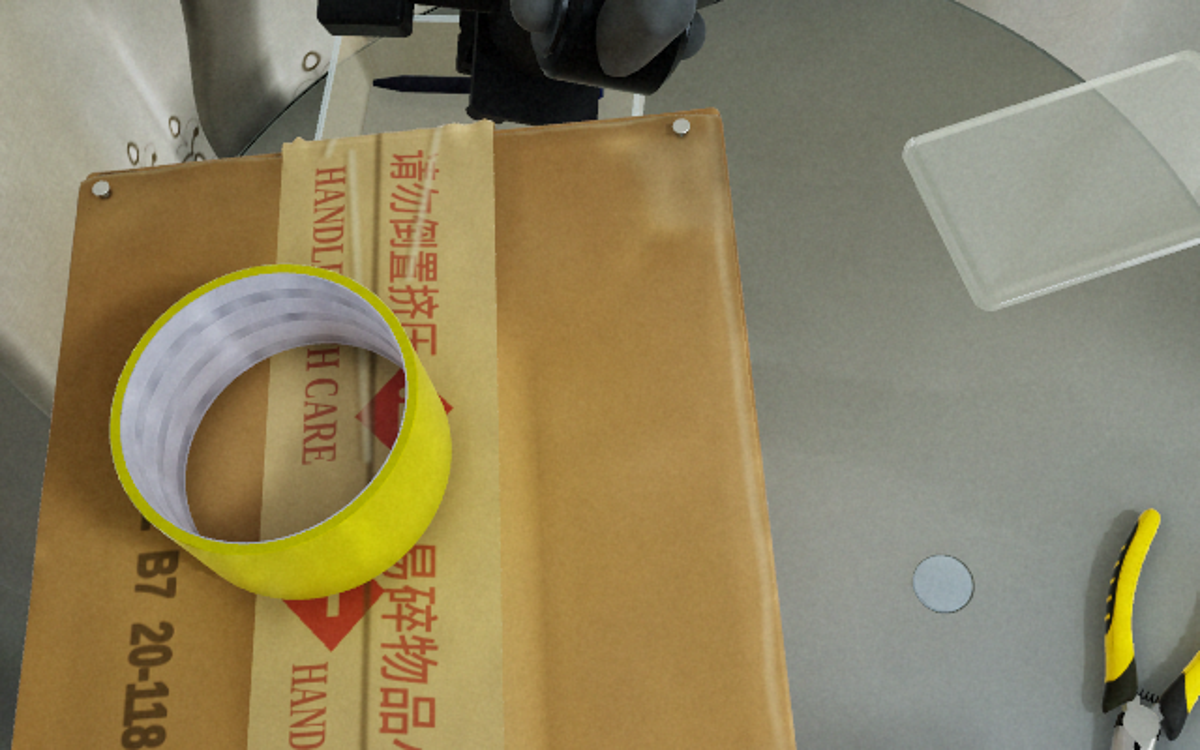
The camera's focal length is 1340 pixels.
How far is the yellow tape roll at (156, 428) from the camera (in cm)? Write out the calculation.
Actual size ≈ 9.5 cm
Edge pixels: (166, 311), (406, 552)
Size in the image = √((406 − 166)² + (552 − 311)²) = 340 px
Distance from the camera = focal length × actual size / size in the image = 1340 × 9.5 / 340 = 37.4 cm
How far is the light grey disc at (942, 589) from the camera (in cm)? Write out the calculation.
Actual size ≈ 2.8 cm
Edge pixels: (942, 555), (942, 613)
Size in the image = 613 − 555 = 58 px
Distance from the camera = focal length × actual size / size in the image = 1340 × 2.8 / 58 = 64.7 cm
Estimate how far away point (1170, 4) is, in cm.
107.3
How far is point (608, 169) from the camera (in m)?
0.43
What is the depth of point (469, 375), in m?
0.41
